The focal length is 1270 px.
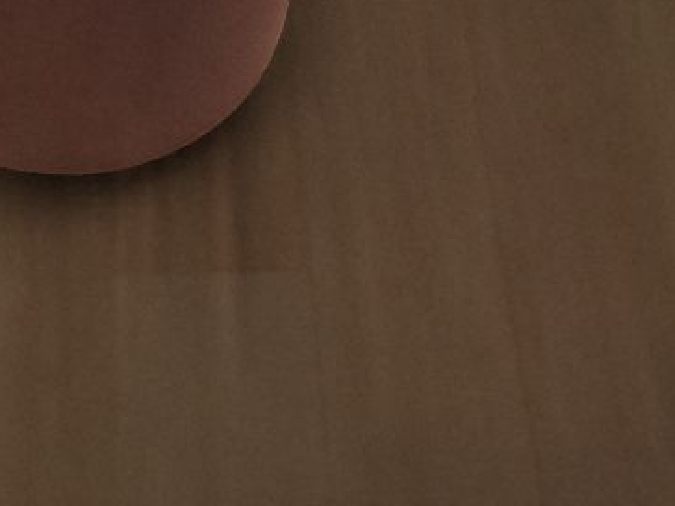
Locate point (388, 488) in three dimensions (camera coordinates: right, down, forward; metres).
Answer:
(0.008, 0.036, 0.201)

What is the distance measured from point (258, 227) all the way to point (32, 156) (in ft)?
0.132

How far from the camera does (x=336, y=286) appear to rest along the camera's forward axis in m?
0.213

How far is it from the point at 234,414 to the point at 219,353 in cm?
1.0

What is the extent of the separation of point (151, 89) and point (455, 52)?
0.229ft

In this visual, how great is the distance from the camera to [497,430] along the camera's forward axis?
0.679ft

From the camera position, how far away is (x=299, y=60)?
0.758 ft

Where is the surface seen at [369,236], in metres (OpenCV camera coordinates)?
(0.005, -0.003, 0.218)

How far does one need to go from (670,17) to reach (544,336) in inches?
2.84

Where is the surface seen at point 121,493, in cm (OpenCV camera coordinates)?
(-3.3, 3.7, 19.4)

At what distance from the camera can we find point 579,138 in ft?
0.761

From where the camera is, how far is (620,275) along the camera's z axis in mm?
222

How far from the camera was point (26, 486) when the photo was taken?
0.632ft

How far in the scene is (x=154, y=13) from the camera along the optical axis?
0.558 feet

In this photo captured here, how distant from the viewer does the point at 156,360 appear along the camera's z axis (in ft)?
0.668

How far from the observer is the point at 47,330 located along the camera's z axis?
0.203m

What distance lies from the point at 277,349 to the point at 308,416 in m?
0.012
